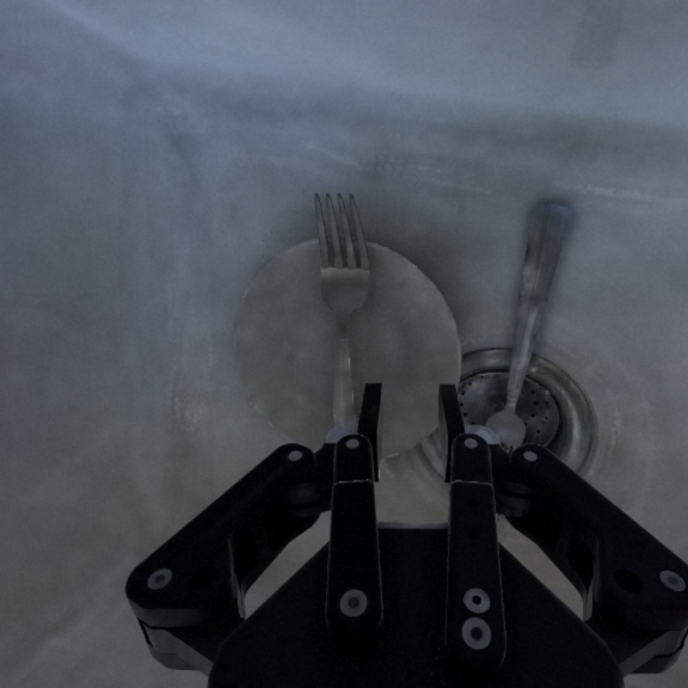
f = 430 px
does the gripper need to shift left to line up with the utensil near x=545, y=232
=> no
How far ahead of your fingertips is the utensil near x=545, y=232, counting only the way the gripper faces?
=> Around 82 mm forward.
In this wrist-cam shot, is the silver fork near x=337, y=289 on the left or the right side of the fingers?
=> I'm going with left.
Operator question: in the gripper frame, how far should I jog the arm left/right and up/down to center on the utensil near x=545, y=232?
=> The sideways and vertical offset from the gripper's axis to the utensil near x=545, y=232 is 75 mm to the right and 56 mm up.
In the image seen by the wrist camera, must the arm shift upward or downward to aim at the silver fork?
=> Direction: up.
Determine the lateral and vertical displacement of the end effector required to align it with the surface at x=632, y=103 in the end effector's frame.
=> Jog 86 mm to the right and 116 mm up.
